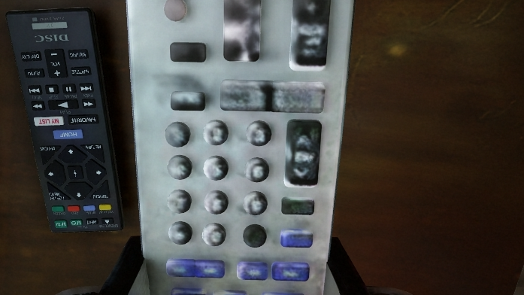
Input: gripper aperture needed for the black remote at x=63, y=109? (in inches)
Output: approximately 1.8 inches
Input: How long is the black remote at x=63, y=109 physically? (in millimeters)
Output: approximately 127 millimeters
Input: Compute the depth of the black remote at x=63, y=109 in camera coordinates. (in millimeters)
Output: approximately 271 millimeters
